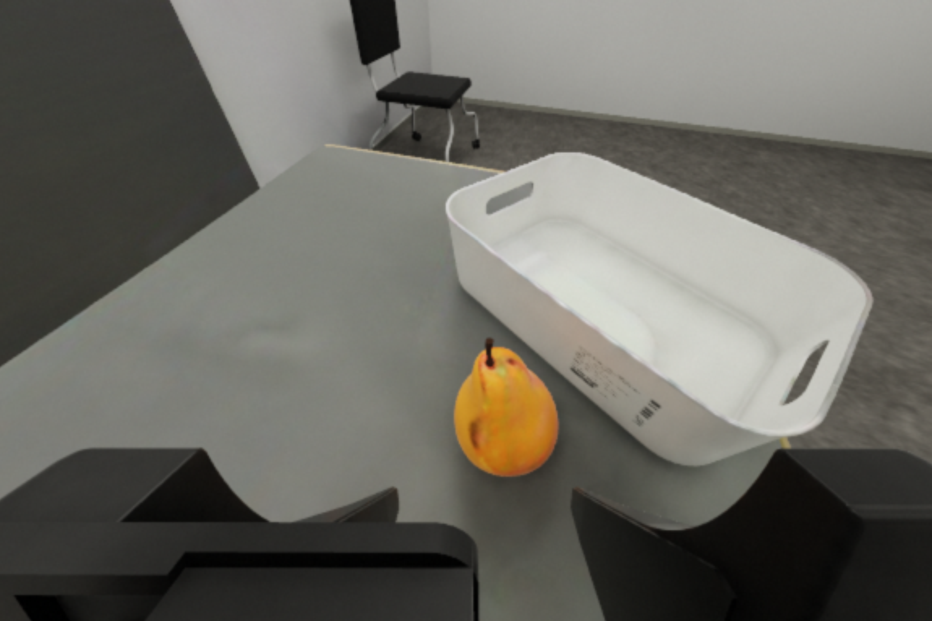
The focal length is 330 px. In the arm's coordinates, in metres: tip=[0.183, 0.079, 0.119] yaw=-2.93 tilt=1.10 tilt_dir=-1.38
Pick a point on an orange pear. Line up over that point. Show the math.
Orange pear: at (490, 427)
Spot straight below the gripper: (477, 531)
Error right in the image ≈ 0.005 m
Error up in the image ≈ 0.042 m
Image right, in the arm's axes = (cos(yaw), sin(yaw)) = (cos(-2.93), sin(-2.93)) = (-0.978, -0.210)
Image up, in the arm's axes = (-sin(yaw), cos(yaw)) = (0.210, -0.978)
Move = error right × image right + error up × image up = 0.005 × (-0.978, -0.210) + 0.042 × (0.210, -0.978) = (0.004, -0.042) m
Target = tip + move = (0.183, 0.079) + (0.004, -0.042) = (0.187, 0.037) m
Length of the move = √(0.004² + (-0.042)²) = 0.042 m
Lined up before moving (within 0.02 m)? 0.042 ≥ 0.02, so no
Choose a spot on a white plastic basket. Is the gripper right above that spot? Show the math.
White plastic basket: at (722, 346)
Spot straight below the gripper: (477, 531)
Error right in the image ≈ 0.227 m
Error up in the image ≈ 0.143 m
Image right, in the arm's axes = (cos(yaw), sin(yaw)) = (cos(-2.93), sin(-2.93)) = (-0.978, -0.210)
Image up, in the arm's axes = (-sin(yaw), cos(yaw)) = (0.210, -0.978)
Move = error right × image right + error up × image up = 0.227 × (-0.978, -0.210) + 0.143 × (0.210, -0.978) = (-0.192, -0.188) m
Target = tip + move = (0.183, 0.079) + (-0.192, -0.188) = (-0.009, -0.109) m
Length of the move = √((-0.192)² + (-0.188)²) = 0.269 m
Lined up (within 0.02 m)? 0.269 ≥ 0.02, so no
